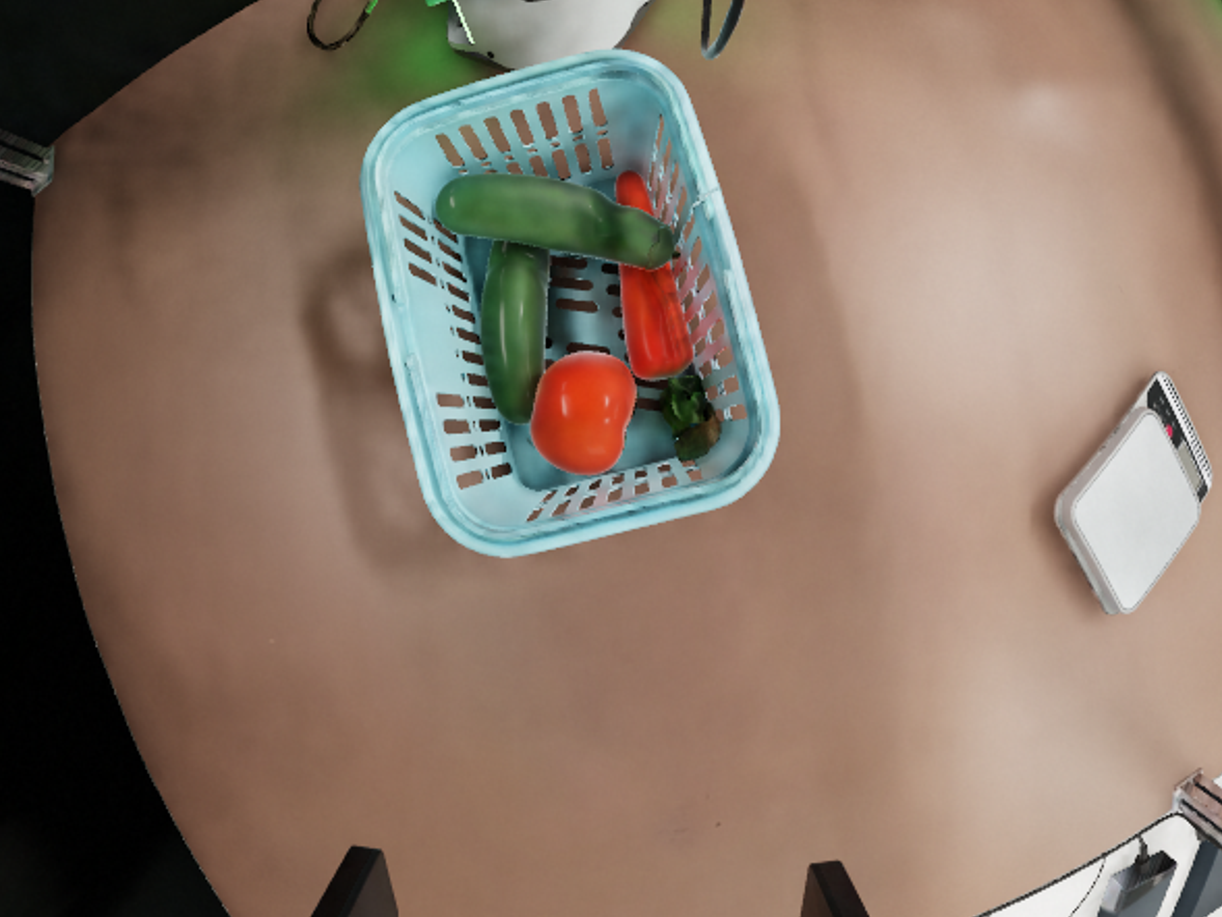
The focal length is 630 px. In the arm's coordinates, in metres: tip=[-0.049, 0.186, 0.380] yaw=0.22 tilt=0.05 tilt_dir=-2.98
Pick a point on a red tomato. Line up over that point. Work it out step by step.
Red tomato: at (586, 413)
Spot straight below the gripper: (633, 550)
Gap right in the image ≈ -0.027 m
Gap up in the image ≈ 0.103 m
Image right, in the arm's axes = (cos(yaw), sin(yaw)) = (cos(0.22), sin(0.22)) = (0.976, 0.218)
Image up, in the arm's axes = (-sin(yaw), cos(yaw)) = (-0.218, 0.976)
Move = gap right * image right + gap up * image up = -0.027 * (0.976, 0.218) + 0.103 * (-0.218, 0.976) = (-0.049, 0.095) m
New position = tip + move = (-0.049, 0.186) + (-0.049, 0.095) = (-0.098, 0.281) m
Distance to move = sqrt((-0.049)^2 + 0.095^2) = 0.107 m
Lined up before the move (within 0.02 m)? 0.107 >= 0.02, so no
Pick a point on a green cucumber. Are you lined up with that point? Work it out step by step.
Green cucumber: at (581, 223)
Spot straight below the gripper: (633, 550)
Gap right in the image ≈ -0.032 m
Gap up in the image ≈ 0.232 m
Image right, in the arm's axes = (cos(yaw), sin(yaw)) = (cos(0.22), sin(0.22)) = (0.976, 0.218)
Image up, in the arm's axes = (-sin(yaw), cos(yaw)) = (-0.218, 0.976)
Move = gap right * image right + gap up * image up = -0.032 * (0.976, 0.218) + 0.232 * (-0.218, 0.976) = (-0.082, 0.219) m
New position = tip + move = (-0.049, 0.186) + (-0.082, 0.219) = (-0.131, 0.405) m
Distance to move = sqrt((-0.082)^2 + 0.219^2) = 0.234 m
Lined up (within 0.02 m)? 0.234 >= 0.02, so no
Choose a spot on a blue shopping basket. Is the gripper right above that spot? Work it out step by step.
Blue shopping basket: at (490, 517)
Spot straight below the gripper: (633, 550)
Gap right in the image ≈ -0.079 m
Gap up in the image ≈ 0.043 m
Image right, in the arm's axes = (cos(yaw), sin(yaw)) = (cos(0.22), sin(0.22)) = (0.976, 0.218)
Image up, in the arm's axes = (-sin(yaw), cos(yaw)) = (-0.218, 0.976)
Move = gap right * image right + gap up * image up = -0.079 * (0.976, 0.218) + 0.043 * (-0.218, 0.976) = (-0.086, 0.025) m
New position = tip + move = (-0.049, 0.186) + (-0.086, 0.025) = (-0.135, 0.211) m
Distance to move = sqrt((-0.086)^2 + 0.025^2) = 0.090 m
Lined up (within 0.02 m)? 0.090 >= 0.02, so no
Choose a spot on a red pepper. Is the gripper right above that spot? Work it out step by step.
Red pepper: at (650, 339)
Spot straight below the gripper: (633, 550)
Gap right in the image ≈ 0.012 m
Gap up in the image ≈ 0.156 m
Image right, in the arm's axes = (cos(yaw), sin(yaw)) = (cos(0.22), sin(0.22)) = (0.976, 0.218)
Image up, in the arm's axes = (-sin(yaw), cos(yaw)) = (-0.218, 0.976)
Move = gap right * image right + gap up * image up = 0.012 * (0.976, 0.218) + 0.156 * (-0.218, 0.976) = (-0.022, 0.155) m
New position = tip + move = (-0.049, 0.186) + (-0.022, 0.155) = (-0.071, 0.341) m
Distance to move = sqrt((-0.022)^2 + 0.155^2) = 0.157 m
Lined up (within 0.02 m)? 0.157 >= 0.02, so no
